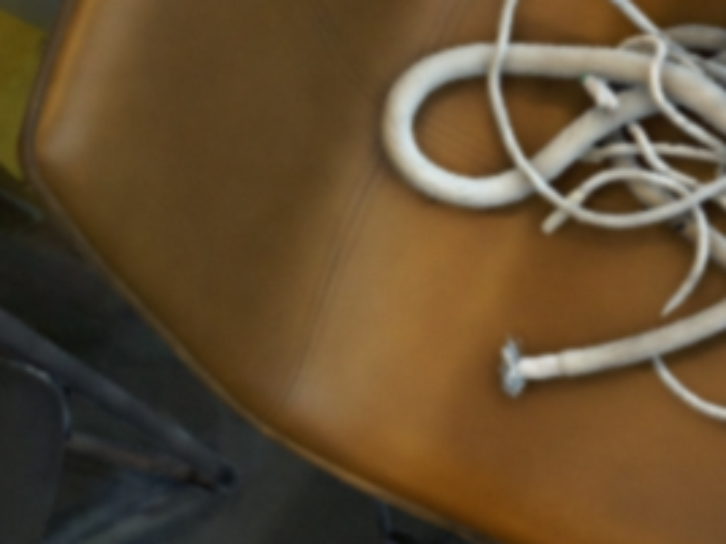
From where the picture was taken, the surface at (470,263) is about 86 cm away.
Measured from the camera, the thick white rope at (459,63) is 86 cm away.
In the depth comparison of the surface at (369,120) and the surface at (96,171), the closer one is the surface at (96,171).
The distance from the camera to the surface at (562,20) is 89 cm.
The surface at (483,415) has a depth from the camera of 81 cm.
